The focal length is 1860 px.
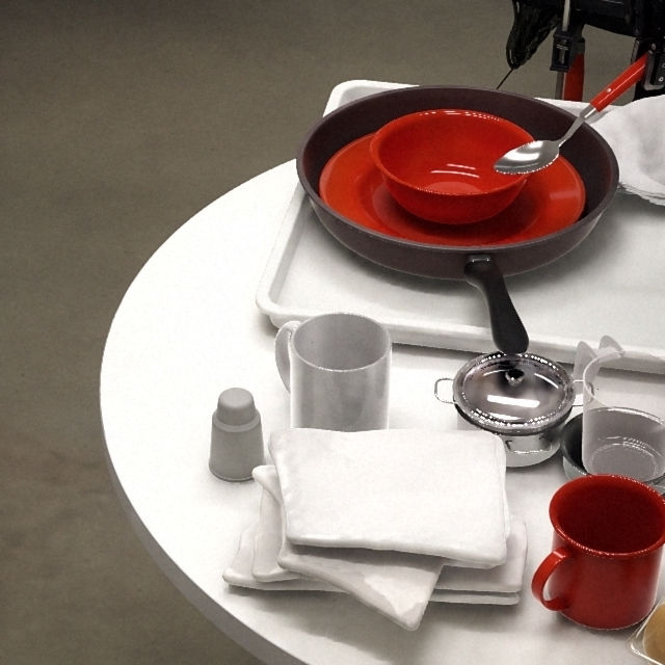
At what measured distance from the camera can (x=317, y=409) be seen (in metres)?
1.491

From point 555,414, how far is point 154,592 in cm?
104.7

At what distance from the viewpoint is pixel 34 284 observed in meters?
2.992

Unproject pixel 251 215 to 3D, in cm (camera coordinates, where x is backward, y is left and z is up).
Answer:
(-183.0, 7.9, 11.5)

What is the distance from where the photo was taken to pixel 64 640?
234.9cm

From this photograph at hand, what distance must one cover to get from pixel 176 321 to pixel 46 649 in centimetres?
80.0

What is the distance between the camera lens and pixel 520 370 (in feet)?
4.985

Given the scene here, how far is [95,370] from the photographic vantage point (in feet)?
9.213

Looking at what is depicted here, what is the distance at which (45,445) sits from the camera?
2.663 metres

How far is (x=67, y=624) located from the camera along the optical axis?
7.779 feet

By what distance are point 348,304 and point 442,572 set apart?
1.278 ft

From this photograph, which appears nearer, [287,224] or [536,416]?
[536,416]

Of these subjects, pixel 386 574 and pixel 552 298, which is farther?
pixel 552 298

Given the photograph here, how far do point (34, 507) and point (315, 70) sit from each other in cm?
133.7

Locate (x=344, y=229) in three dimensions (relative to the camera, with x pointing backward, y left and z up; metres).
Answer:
(-1.720, -0.011, 0.095)

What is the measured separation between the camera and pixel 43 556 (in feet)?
8.117

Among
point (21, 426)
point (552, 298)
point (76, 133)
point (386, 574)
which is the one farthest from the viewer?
point (76, 133)

